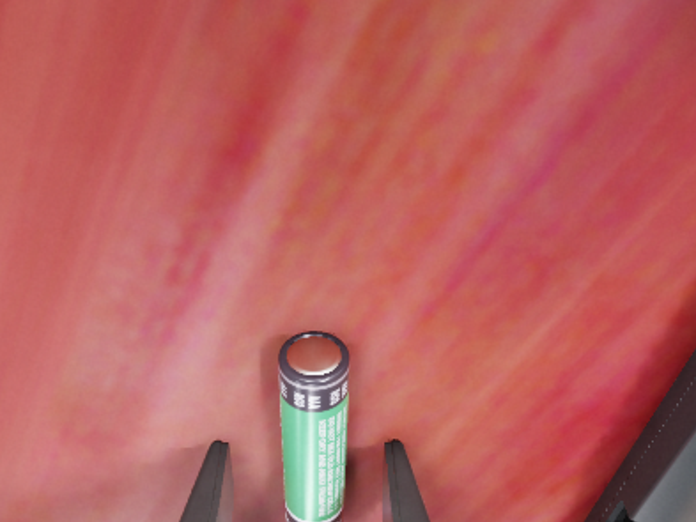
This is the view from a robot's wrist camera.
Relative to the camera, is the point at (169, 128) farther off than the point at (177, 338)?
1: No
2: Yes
1: No
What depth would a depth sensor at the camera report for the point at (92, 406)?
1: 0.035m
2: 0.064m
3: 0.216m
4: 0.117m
4: 0.117m
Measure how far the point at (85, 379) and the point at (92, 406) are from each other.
0.006m
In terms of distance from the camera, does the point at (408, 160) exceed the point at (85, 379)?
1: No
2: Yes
1: No
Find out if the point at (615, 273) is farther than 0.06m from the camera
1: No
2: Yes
2: Yes
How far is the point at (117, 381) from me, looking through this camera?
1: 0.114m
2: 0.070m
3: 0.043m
1: 0.114m
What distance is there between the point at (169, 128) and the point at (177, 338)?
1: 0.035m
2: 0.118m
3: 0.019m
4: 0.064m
1: 0.035m
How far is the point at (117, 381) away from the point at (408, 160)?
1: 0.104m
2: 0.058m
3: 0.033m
2: 0.058m
